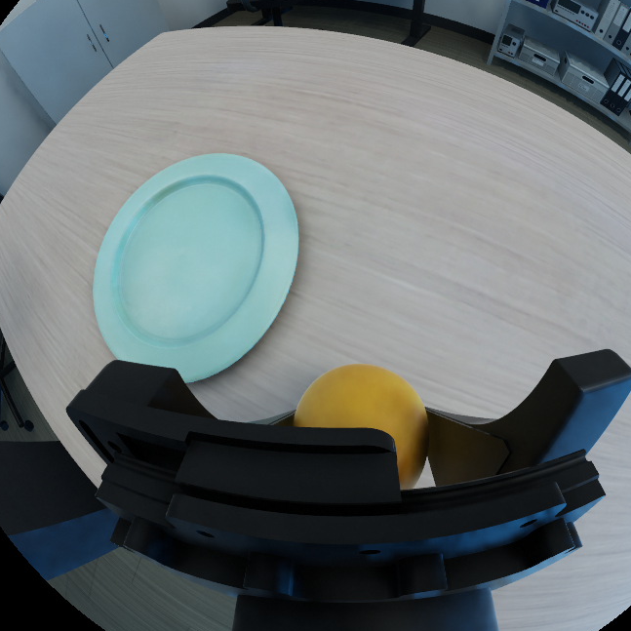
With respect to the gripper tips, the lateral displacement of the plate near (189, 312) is fifteen centimetres to the left.
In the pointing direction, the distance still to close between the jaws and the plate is ten centimetres.
